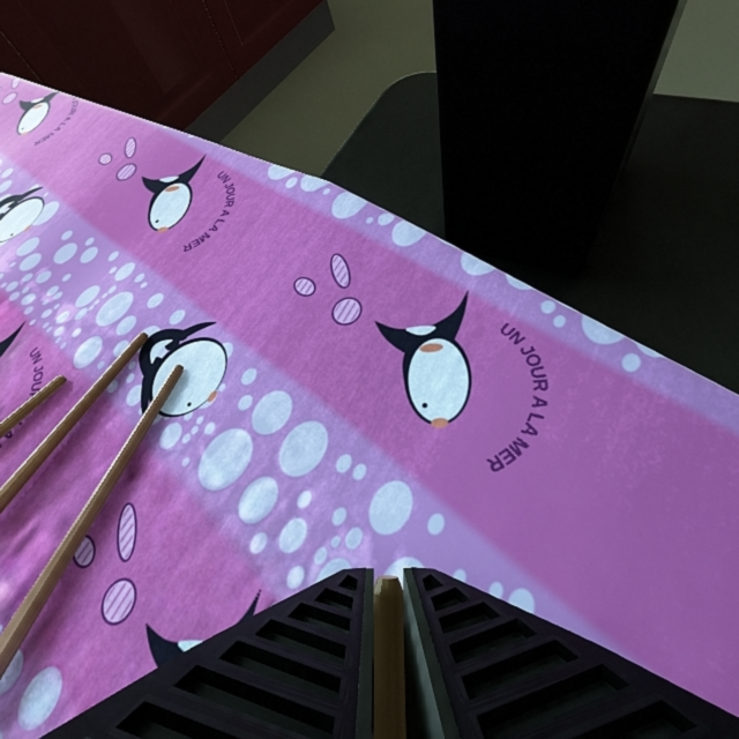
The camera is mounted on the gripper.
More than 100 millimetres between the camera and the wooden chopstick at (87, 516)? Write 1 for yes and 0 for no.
1
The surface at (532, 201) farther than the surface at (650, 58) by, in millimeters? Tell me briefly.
by 122 millimetres
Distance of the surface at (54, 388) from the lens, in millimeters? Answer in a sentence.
Its depth is about 209 millimetres.
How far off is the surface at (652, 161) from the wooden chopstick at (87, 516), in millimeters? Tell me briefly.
Estimated: 609 millimetres.
